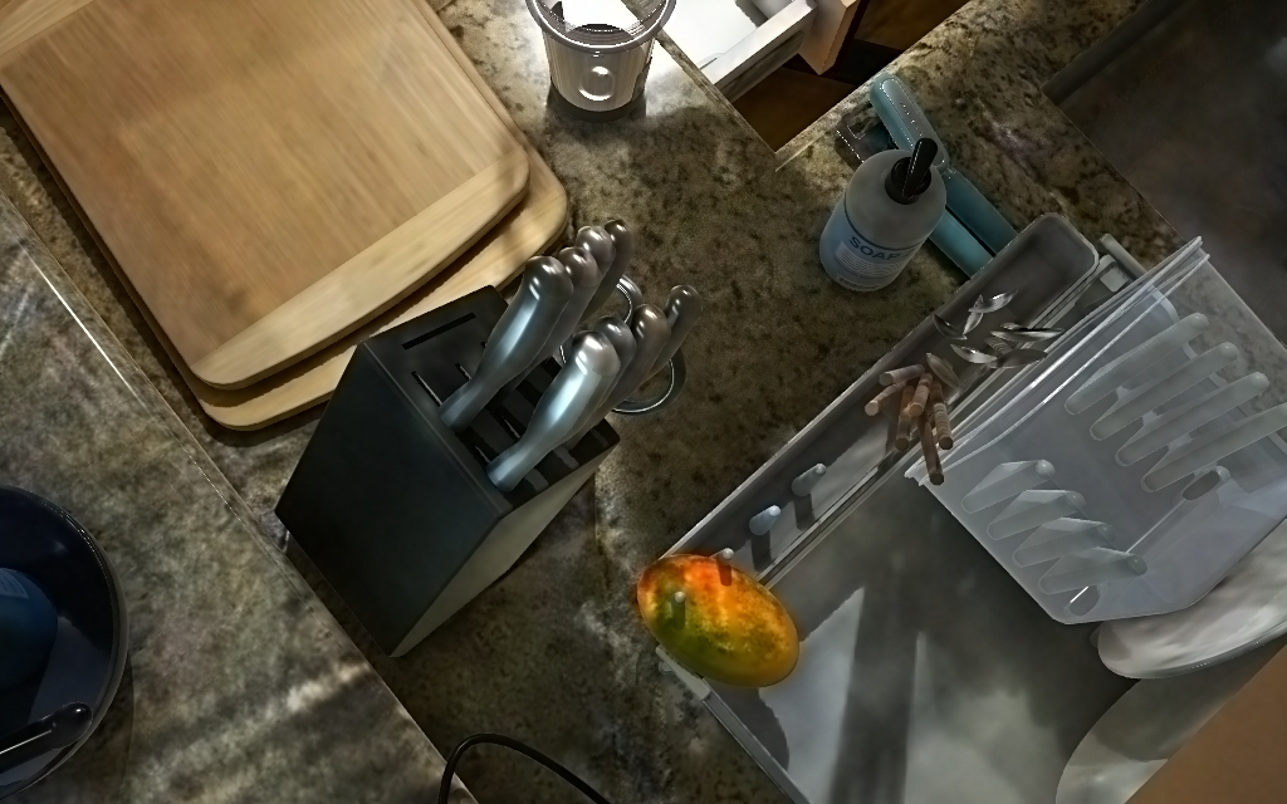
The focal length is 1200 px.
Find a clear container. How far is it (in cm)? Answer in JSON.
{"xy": [1110, 436], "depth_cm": 66.5}
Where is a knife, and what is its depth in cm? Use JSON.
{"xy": [549, 421], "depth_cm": 59.8}
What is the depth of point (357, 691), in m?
0.72
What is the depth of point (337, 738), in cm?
71.0
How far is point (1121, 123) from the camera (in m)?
1.13
